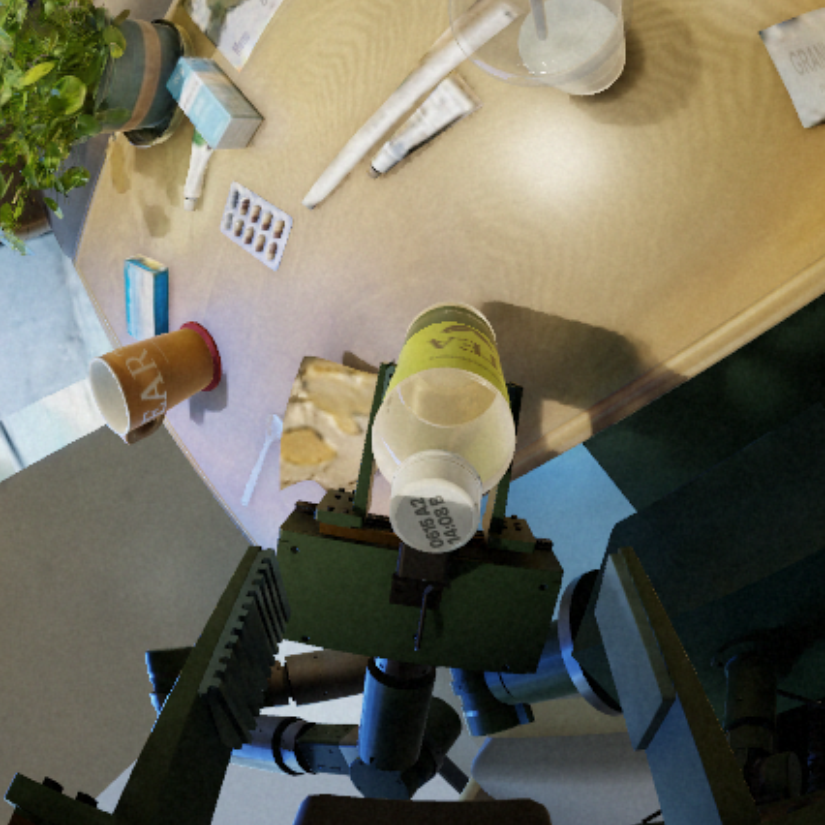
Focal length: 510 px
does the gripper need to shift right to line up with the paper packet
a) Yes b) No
a
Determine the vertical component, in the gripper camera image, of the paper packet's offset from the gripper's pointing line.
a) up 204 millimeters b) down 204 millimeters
a
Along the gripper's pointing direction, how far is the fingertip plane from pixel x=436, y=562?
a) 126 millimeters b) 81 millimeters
b
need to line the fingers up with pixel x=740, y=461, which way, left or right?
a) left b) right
b
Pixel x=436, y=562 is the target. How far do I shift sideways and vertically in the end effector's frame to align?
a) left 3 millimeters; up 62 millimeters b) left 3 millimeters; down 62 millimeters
b
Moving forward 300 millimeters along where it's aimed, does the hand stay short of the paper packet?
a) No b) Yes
a
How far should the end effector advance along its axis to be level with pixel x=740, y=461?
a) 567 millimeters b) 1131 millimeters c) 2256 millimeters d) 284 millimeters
d
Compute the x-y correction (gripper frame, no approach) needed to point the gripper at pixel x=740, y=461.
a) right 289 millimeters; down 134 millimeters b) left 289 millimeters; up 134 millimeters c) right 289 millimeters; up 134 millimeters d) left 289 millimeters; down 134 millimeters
a
